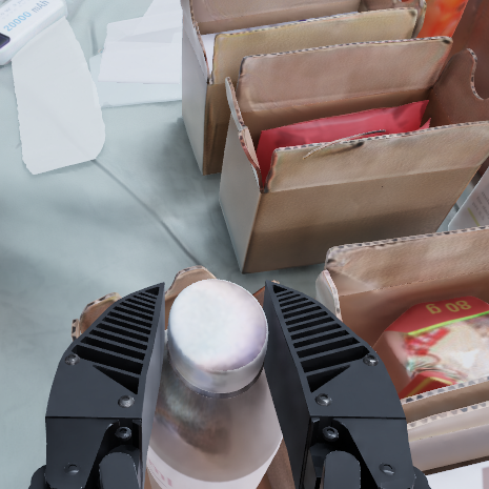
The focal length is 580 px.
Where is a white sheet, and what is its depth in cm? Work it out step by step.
Location: (51, 141)
Endpoints: (16, 102), (95, 84)
Apparent size = sqrt((95 - 16)^2 + (102 - 84)^2) = 81 px
Physical size: about 10.4 cm
Distance from the camera = focal length * physical size / apparent size = 580 * 10.4 / 81 = 74.5 cm
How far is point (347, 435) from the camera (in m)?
0.130
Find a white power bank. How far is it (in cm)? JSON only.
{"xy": [5, 27], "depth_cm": 80.1}
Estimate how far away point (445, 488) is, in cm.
36.3
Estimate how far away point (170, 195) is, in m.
0.678
